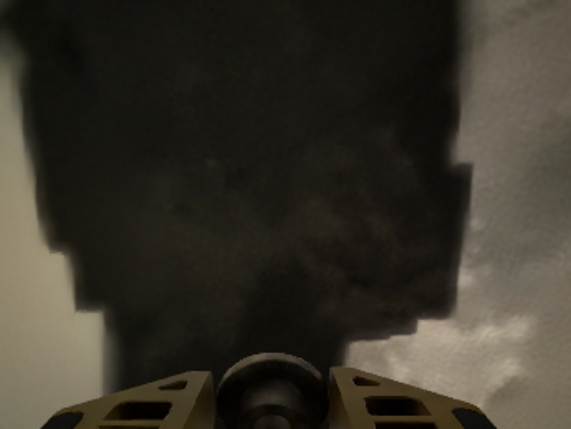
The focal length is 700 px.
Operator: Which is farther from the spot the photo was taken from, the dark cylinder at column 280, row 401 or the spot at pixel column 101, row 424? Answer in a sentence.
Robot: Comparing the spot at pixel column 101, row 424 and the dark cylinder at column 280, row 401, the more distant object is the dark cylinder at column 280, row 401.
Operator: Which is farther from the spot the photo was taken from, the spot at pixel column 220, row 409 or the spot at pixel column 439, row 409? Answer in a sentence.
Robot: Comparing the spot at pixel column 439, row 409 and the spot at pixel column 220, row 409, the more distant object is the spot at pixel column 220, row 409.
Operator: Which is farther from the spot the photo was taken from, the spot at pixel column 345, row 371 or the spot at pixel column 361, row 423? Answer in a sentence.
Robot: Comparing the spot at pixel column 361, row 423 and the spot at pixel column 345, row 371, the more distant object is the spot at pixel column 345, row 371.
Operator: Depth estimate for the spot at pixel column 242, row 404, please. Measure in millimeters. Answer in a sentence.
Robot: Along the camera's viewing axis, the spot at pixel column 242, row 404 is 153 millimetres out.
Operator: Would you say the spot at pixel column 300, row 406 sits under 70 millimetres away from the camera?
Robot: Nope.
Operator: How long would a straight line from the spot at pixel column 361, row 423 to the spot at pixel column 242, row 404 be? Measure in millimeters. Answer in a sentence.
Robot: The vector from the spot at pixel column 361, row 423 to the spot at pixel column 242, row 404 has a length of 39 millimetres.
